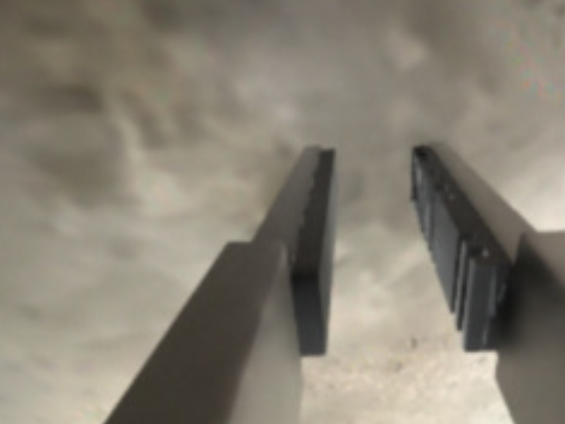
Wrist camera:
(1) Which of the spot at (152, 255) and the spot at (338, 17) is at the front, depth-wise?
Solution: Of the spot at (338, 17) and the spot at (152, 255), the one nearer the lens is the spot at (338, 17).
(2) Which of the spot at (25, 298) and the spot at (415, 97) is at the front, depth-wise?
Solution: Of the spot at (415, 97) and the spot at (25, 298), the one nearer the lens is the spot at (415, 97).
(3) Which of the spot at (439, 324) and the spot at (559, 140) is at the front, depth-wise?
Solution: Of the spot at (559, 140) and the spot at (439, 324), the one nearer the lens is the spot at (559, 140).
(4) Judge whether the spot at (496, 415) lies more than 100 millimetres away from the camera.
Solution: yes
(5) Calculate the distance from the spot at (338, 17) to the spot at (152, 255). Answer in mm.
Solution: The spot at (338, 17) and the spot at (152, 255) are 131 millimetres apart.
